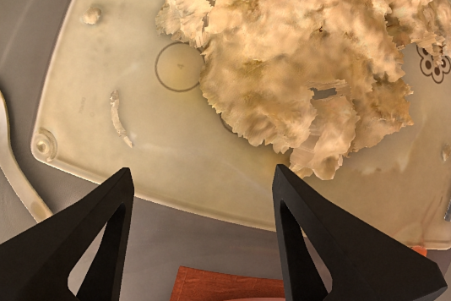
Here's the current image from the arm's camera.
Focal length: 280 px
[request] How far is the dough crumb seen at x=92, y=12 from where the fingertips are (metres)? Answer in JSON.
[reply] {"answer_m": 0.200}
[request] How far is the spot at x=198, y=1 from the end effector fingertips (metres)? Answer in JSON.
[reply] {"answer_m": 0.130}
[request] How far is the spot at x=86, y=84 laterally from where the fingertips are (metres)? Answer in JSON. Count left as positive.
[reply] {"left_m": 0.111}
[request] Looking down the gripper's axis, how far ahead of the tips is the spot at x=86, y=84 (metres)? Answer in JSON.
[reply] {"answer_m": 0.133}
